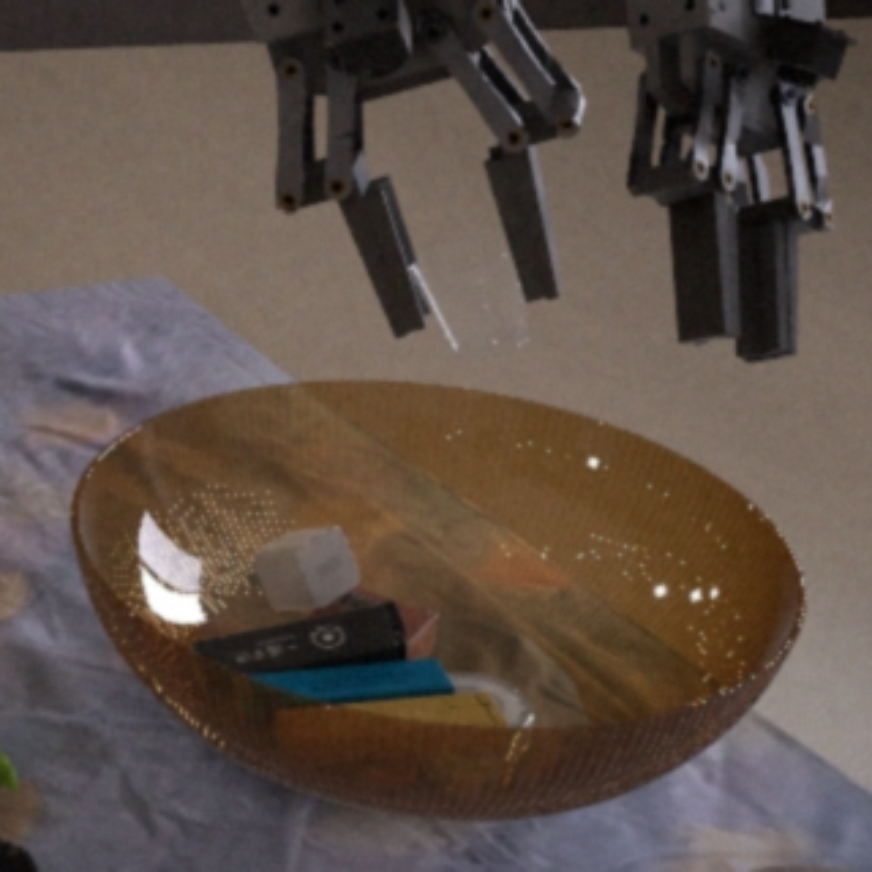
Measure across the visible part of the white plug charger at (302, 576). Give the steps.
Physical size ~ 3.1 cm
Opposite edges: (297, 531), (306, 607)
Size in the image = sqrt((306 - 297)**2 + (607 - 531)**2) = 77 px
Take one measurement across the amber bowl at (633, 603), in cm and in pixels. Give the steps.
Physical size ~ 26.4 cm
Opposite edges: (76, 551), (789, 653)
Size in the image = sqrt((789 - 76)**2 + (653 - 551)**2) = 720 px
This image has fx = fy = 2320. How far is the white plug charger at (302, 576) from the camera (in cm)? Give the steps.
Distance from the camera = focal length * physical size / size in the image = 2320 * 3.1 / 77 = 93.4 cm
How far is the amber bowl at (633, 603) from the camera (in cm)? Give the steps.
Distance from the camera = focal length * physical size / size in the image = 2320 * 26.4 / 720 = 85.1 cm
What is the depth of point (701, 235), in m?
0.946
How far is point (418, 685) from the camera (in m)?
0.845
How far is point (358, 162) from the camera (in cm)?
86.0
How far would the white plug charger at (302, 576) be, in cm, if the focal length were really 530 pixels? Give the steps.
Distance from the camera = focal length * physical size / size in the image = 530 * 3.1 / 77 = 21.3 cm
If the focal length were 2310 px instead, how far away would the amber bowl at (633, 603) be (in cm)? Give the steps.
Distance from the camera = focal length * physical size / size in the image = 2310 * 26.4 / 720 = 84.7 cm
